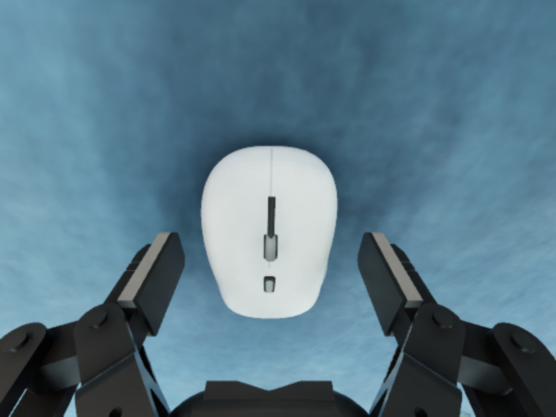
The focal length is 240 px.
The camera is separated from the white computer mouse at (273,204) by 89 mm.
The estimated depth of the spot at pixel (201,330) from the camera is 178 mm.
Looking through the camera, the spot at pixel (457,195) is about 116 mm away.
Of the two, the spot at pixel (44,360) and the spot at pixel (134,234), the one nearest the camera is the spot at pixel (44,360).
